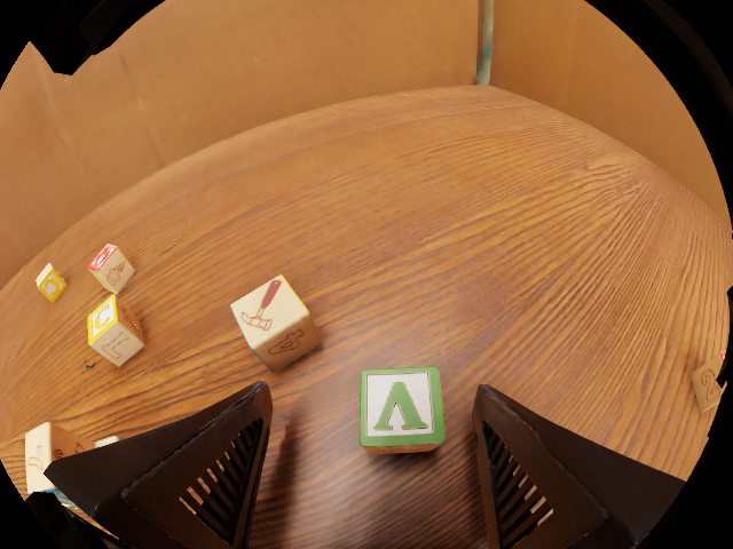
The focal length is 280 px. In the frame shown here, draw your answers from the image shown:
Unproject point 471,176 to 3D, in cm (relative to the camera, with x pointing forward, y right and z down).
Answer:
(23.9, 9.7, -9.1)

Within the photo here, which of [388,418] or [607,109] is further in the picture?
[607,109]

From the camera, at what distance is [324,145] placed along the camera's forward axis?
306mm

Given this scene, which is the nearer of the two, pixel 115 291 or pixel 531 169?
pixel 115 291

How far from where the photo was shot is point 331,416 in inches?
4.55

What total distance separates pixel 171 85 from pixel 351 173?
0.329 m

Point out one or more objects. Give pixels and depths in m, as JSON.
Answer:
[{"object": "red topped block", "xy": [104, 267], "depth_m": 0.159}, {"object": "yellow topped block", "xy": [108, 333], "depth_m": 0.118}, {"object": "hammer alphabet block", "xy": [276, 308], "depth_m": 0.121}]

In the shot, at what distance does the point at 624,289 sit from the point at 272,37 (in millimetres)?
525

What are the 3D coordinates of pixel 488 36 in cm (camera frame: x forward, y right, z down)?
(47.5, 30.1, -58.8)

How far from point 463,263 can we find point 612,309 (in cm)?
11.0

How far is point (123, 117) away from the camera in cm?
26.4

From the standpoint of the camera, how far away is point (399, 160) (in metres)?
0.266

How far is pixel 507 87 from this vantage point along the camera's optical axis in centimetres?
51.0

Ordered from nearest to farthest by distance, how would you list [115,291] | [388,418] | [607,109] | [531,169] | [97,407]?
[388,418] < [97,407] < [115,291] < [531,169] < [607,109]

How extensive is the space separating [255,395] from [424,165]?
0.246 meters

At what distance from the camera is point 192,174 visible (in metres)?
0.306

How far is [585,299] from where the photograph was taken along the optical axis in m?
0.143

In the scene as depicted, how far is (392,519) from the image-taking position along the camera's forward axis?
0.273 ft
